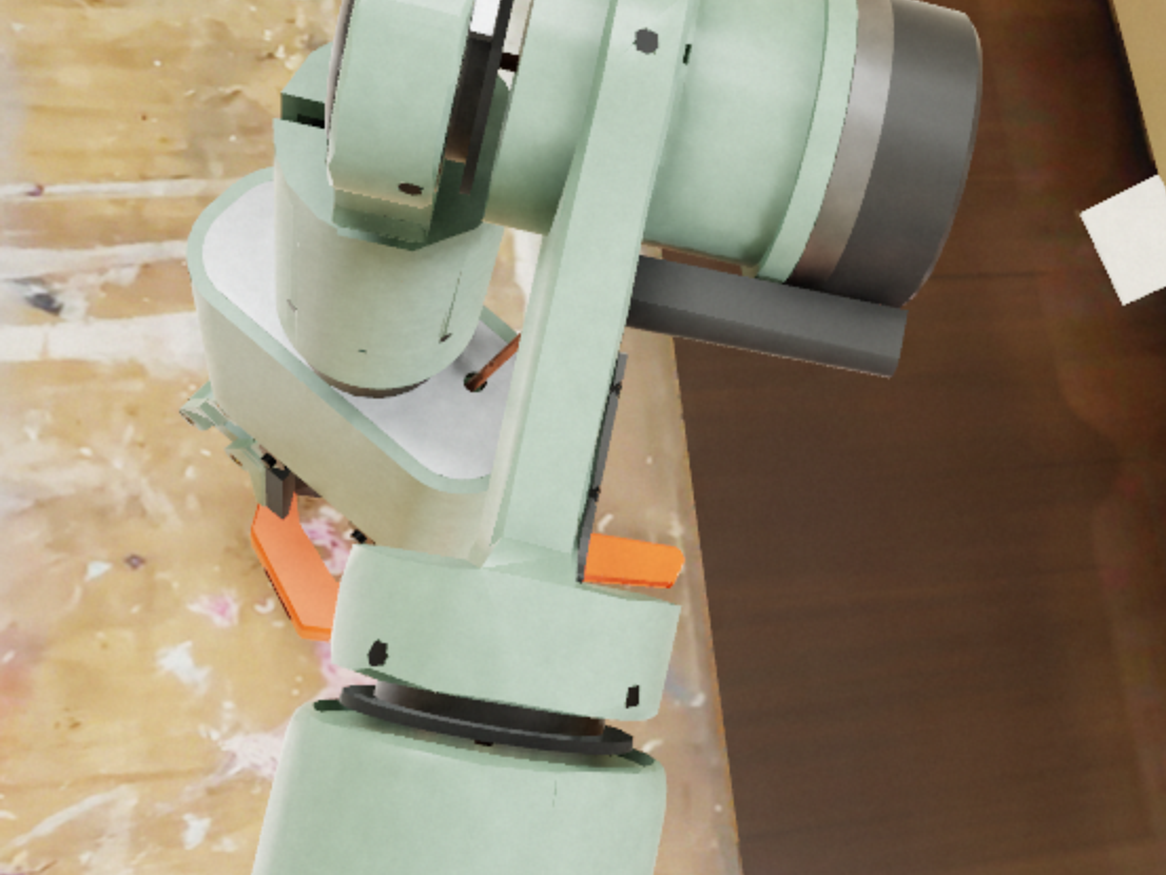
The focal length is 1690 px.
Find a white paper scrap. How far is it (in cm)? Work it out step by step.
Pixel: (1145, 245)
Endpoints: (1119, 194), (1162, 286)
Apparent size = √((1162 - 1119)² + (286 - 194)²) = 102 px
True size ≈ 10.3 cm
Depth = focal length × true size / apparent size = 1690 × 10.3 / 102 = 170.7 cm
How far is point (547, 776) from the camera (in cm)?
24.9
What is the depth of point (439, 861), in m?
0.24
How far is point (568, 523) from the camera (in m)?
0.26
